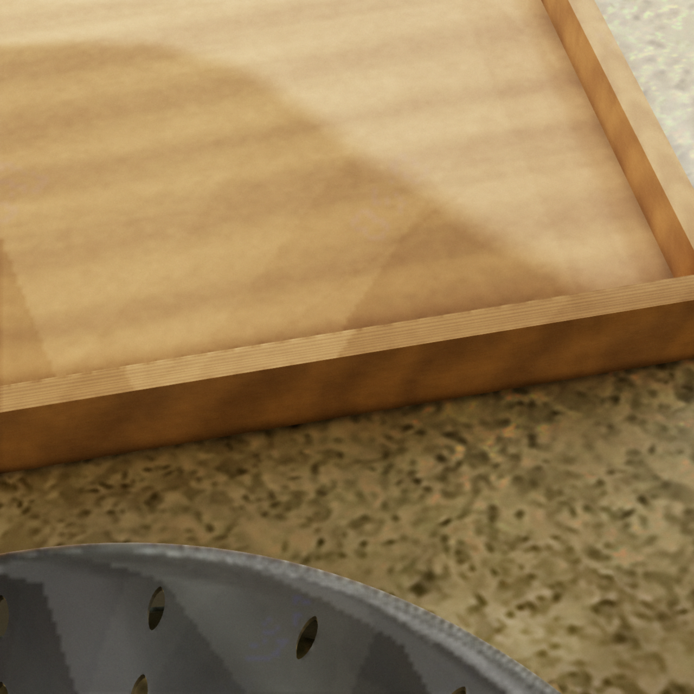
Question: Depth-wise, the spot at 670,128 or the spot at 586,488: which comes first?
Answer: spot at 586,488

Question: How far is the wooden tray wall @ 133,404 from me, looking through this camera, in centimeters? Round it.
Answer: 28

Question: Distance of the spot at 482,418 from the lens, in centimeters? Round it.
Answer: 30

Question: So is the spot at 380,551 further from the camera than 62 centimeters, would you say? (yes/no)
Answer: no

